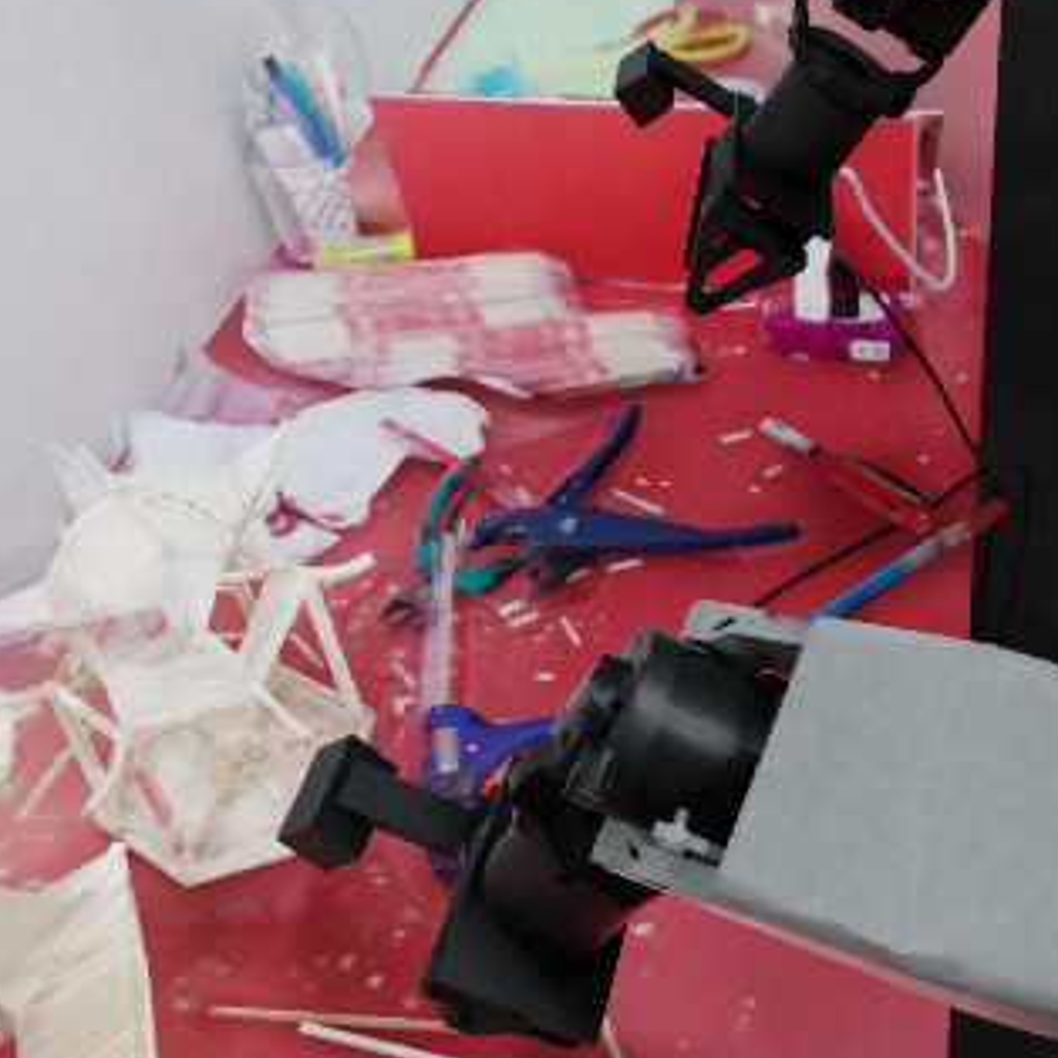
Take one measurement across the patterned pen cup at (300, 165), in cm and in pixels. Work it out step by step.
Actual span: about 14.3 cm
Opposite edges: (283, 60), (314, 245)
Span in pixels = sqrt((314 - 283)^2 + (245 - 60)^2) = 188 px
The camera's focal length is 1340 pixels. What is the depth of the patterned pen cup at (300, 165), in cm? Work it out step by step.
Distance from the camera = focal length * actual span / span in pixels = 1340 * 14.3 / 188 = 101.9 cm
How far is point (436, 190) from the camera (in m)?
1.07
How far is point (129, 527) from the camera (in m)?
0.59
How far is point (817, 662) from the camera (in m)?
0.39
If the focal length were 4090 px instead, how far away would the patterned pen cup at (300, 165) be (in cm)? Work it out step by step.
Distance from the camera = focal length * actual span / span in pixels = 4090 * 14.3 / 188 = 311.1 cm
